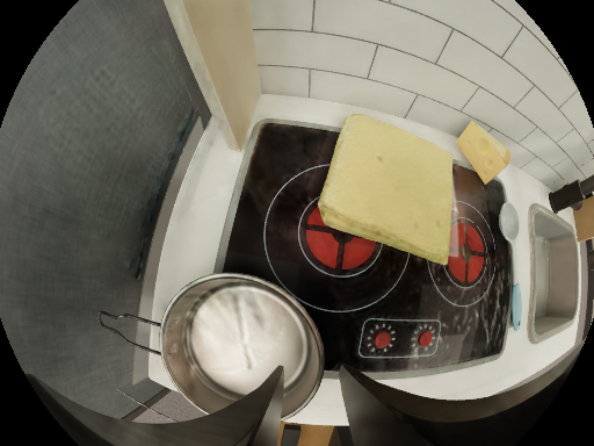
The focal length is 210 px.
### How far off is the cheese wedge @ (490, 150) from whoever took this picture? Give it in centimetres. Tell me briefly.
The camera is 13.6 centimetres from the cheese wedge @ (490, 150).

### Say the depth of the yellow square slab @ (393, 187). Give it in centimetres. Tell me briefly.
Somewhere near 14.7 centimetres.

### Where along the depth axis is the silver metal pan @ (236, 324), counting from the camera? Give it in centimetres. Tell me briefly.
I'd estimate 12.7 centimetres.

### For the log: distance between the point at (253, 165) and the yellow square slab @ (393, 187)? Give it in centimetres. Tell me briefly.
My estimate is 10.7 centimetres.

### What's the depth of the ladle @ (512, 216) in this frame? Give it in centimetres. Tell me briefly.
Looks like 14.1 centimetres.

